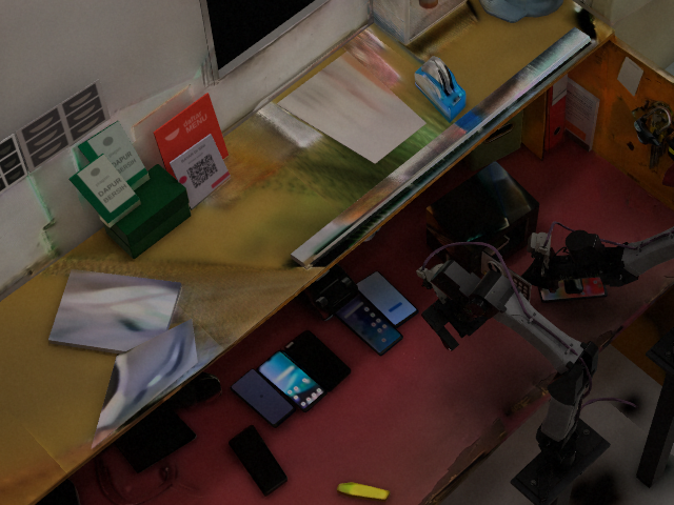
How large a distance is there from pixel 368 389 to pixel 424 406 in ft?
0.455

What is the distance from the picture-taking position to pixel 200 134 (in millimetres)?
3118

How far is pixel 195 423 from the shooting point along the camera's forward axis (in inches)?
132.19

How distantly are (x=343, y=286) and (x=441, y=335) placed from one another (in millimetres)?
511

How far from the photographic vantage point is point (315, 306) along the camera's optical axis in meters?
3.463

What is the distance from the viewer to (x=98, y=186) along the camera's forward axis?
293.7 centimetres

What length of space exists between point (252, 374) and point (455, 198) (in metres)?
0.640

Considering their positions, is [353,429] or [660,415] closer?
[353,429]

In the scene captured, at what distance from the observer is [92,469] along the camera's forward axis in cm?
330.6

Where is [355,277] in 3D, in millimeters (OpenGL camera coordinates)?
(45, -60, -3555)

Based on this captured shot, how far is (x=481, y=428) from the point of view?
3.316 meters

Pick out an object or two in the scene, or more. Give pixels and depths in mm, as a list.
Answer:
- loose paper (139, 368): 2911 mm
- blue screen phone (378, 340): 3445 mm
- cyan screen phone (296, 381): 3394 mm
- green box (151, 214): 3036 mm
- flat white sheet (361, 99): 3297 mm

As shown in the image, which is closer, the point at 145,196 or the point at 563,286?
the point at 145,196

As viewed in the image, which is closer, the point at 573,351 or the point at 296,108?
the point at 573,351

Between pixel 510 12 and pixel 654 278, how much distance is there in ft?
2.399

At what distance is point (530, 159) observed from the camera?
3725 mm

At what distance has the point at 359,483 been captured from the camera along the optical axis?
325.6 centimetres

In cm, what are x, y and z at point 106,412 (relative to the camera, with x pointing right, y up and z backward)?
(-45.4, -31.7, -286.8)
